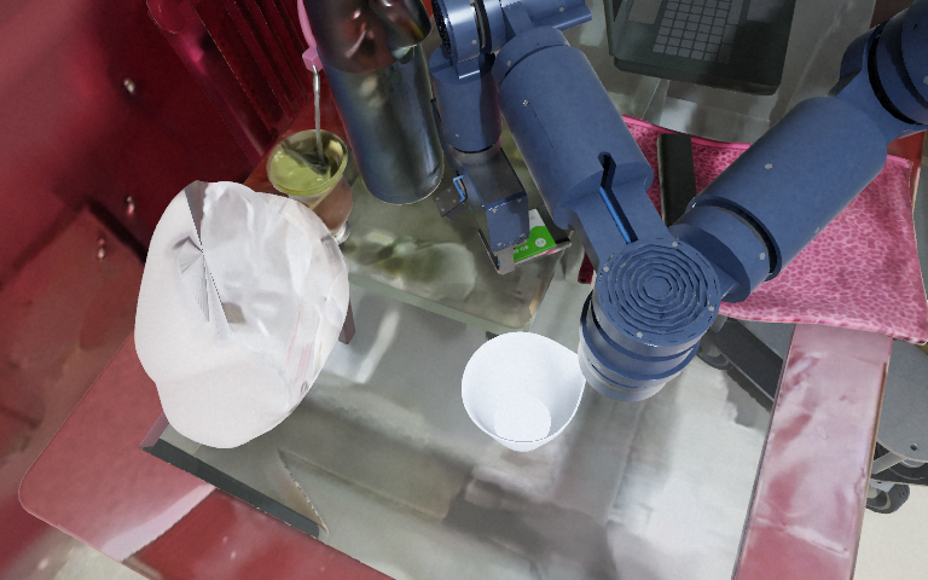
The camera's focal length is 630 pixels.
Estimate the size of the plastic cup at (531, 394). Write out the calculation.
Physical size ≈ 11.2 cm
Edge pixels: (471, 358), (571, 418)
Size in pixels = √((571 − 471)² + (418 − 358)²) = 117 px
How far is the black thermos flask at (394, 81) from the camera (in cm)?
72.0
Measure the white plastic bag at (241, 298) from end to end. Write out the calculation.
Physical size ≈ 27.6 cm
Edge pixels: (199, 443), (273, 194)
Size in pixels = √((273 − 199)² + (443 − 194)²) = 260 px
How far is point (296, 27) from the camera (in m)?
0.998
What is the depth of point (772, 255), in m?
0.444
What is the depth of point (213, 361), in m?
0.480
